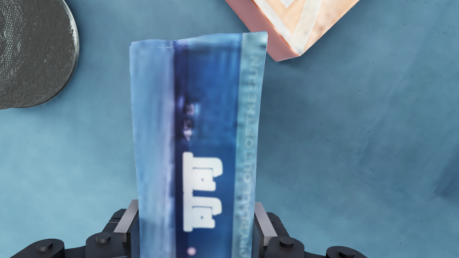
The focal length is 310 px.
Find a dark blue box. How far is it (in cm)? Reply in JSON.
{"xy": [199, 249], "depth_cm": 13.4}
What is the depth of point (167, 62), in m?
0.116
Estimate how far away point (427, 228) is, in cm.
22.1
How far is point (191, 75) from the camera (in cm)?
11.7
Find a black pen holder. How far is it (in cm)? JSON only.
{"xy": [21, 52], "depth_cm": 14.5}
